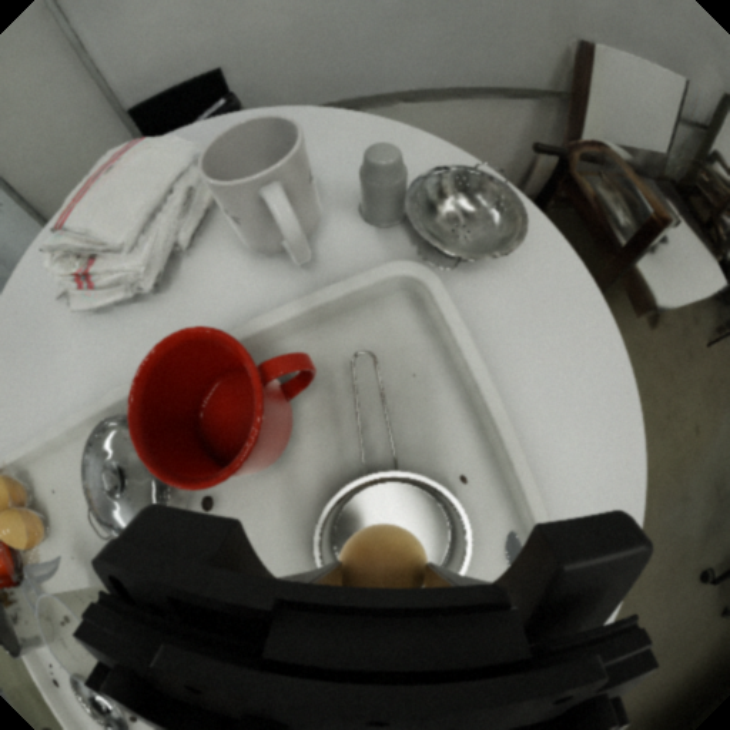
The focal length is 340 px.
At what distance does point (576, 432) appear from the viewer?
23.0 centimetres

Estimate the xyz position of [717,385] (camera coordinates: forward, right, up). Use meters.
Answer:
(0.886, 1.513, -0.089)

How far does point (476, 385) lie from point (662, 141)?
3.679ft

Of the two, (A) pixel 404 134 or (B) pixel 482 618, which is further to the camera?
(A) pixel 404 134

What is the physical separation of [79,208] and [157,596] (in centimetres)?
36.0

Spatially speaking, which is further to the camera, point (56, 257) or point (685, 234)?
point (685, 234)

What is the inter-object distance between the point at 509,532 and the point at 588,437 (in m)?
0.10

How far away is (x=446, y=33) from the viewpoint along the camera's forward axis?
43.1 cm

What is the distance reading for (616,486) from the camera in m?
0.21

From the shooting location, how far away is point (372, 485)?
224mm

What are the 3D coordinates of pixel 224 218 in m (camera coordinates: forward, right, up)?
(0.300, -0.141, 0.147)

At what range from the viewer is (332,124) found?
0.33m

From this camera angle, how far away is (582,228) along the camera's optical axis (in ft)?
3.59

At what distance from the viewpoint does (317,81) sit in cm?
51.0

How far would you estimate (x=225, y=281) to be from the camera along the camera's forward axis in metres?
0.28

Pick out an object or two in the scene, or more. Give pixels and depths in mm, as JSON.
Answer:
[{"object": "white folded towels", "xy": [131, 274], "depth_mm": 234}, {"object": "towel", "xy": [114, 196], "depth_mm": 224}, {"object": "steel colander", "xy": [459, 203], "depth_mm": 273}, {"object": "red mug", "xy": [218, 427], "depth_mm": 240}, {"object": "white mug", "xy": [275, 156], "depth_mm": 252}, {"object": "grey container", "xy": [379, 178], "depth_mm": 231}]

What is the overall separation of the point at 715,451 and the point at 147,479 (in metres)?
1.72

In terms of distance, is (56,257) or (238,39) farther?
(238,39)
